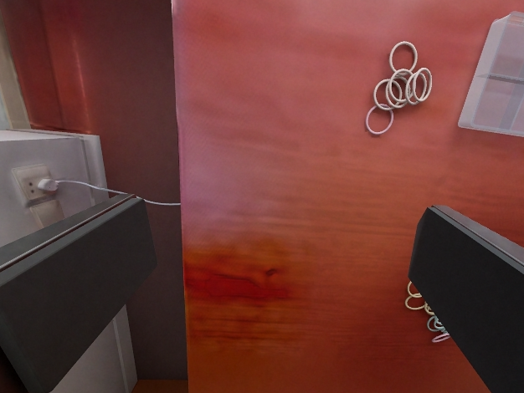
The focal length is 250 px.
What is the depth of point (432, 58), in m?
0.17
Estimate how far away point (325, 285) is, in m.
0.23
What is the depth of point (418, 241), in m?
0.08
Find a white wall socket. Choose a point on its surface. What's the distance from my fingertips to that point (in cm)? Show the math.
Where the fingertips would meet: pixel (284, 238), depth ≈ 7.7 cm
White wall socket: pixel (38, 175), depth ≈ 62.0 cm
Forward = object depth − fingertip depth = 62.0 − 7.7 = 54.3 cm
Right of the fingertips ≈ -61.4 cm
Down from the fingertips ≈ -12.6 cm
Straight-line distance = √(forward² + right² + down²) = √(54.3² + (-61.4)² + (-12.6)²) = 82.9 cm
